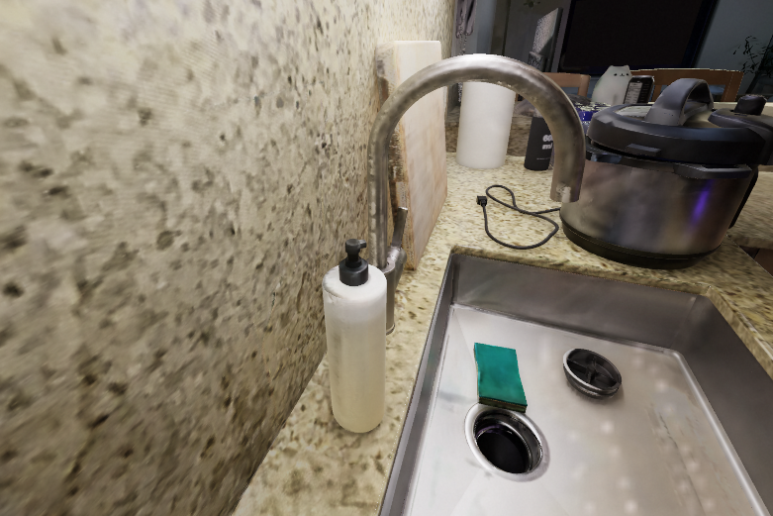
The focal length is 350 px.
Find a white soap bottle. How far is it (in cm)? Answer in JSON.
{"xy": [363, 320], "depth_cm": 29.8}
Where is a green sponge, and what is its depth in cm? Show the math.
Pixel: (493, 373)
Edge pixels: (497, 345), (502, 408)
Size in pixels = sqrt((502 - 497)^2 + (408 - 345)^2) = 63 px
Physical size: about 11.1 cm
Distance from the camera = focal length * physical size / size in pixels = 350 * 11.1 / 63 = 61.7 cm
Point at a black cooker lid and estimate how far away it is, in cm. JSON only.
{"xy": [659, 131], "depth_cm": 51.4}
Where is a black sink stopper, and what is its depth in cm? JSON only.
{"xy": [607, 376], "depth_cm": 55.4}
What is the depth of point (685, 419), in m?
0.51
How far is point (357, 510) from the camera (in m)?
0.30
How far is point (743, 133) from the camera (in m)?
0.48
